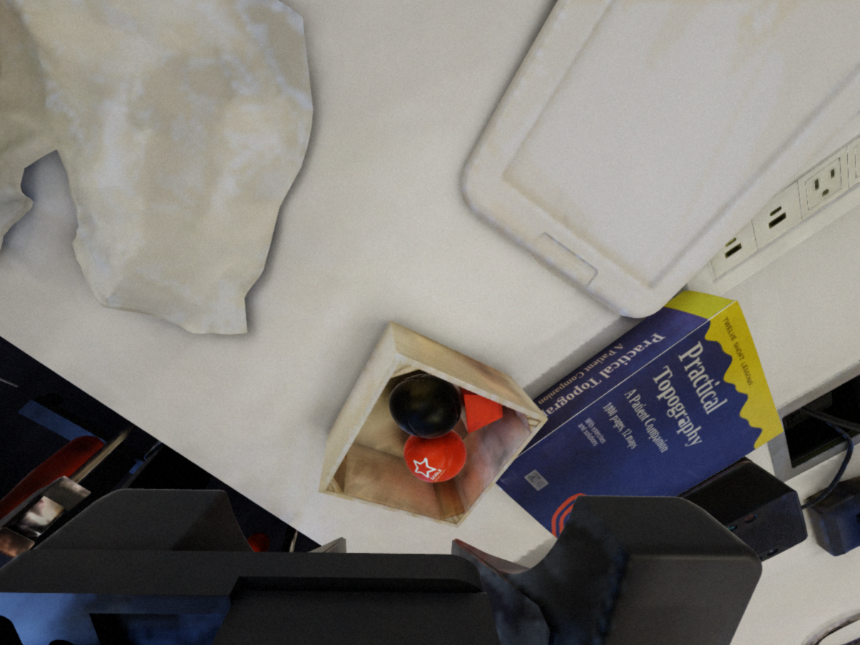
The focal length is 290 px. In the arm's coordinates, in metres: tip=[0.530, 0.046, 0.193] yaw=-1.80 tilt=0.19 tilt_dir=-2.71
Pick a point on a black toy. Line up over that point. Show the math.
Black toy: at (418, 395)
Where the gripper would land: (383, 388)
Offset right in the image ≈ 0.024 m
Offset up in the image ≈ 0.019 m, after correcting for the viewing angle (in raw pixels, the point is below the landing spot)
Image right, in the arm's axes = (cos(yaw), sin(yaw)) = (cos(-1.80), sin(-1.80)) = (-0.227, -0.974)
Image up, in the arm's axes = (-sin(yaw), cos(yaw)) = (0.974, -0.227)
Move = offset right × image right + offset up × image up = 0.024 × (-0.227, -0.974) + 0.019 × (0.974, -0.227) = (0.013, -0.028) m
Target = tip + move = (0.530, 0.046) + (0.013, -0.028) = (0.543, 0.018) m
Distance to move = √(0.013² + (-0.028)²) = 0.031 m
Already lined up (within 0.02 m)? 0.031 ≥ 0.02, so no
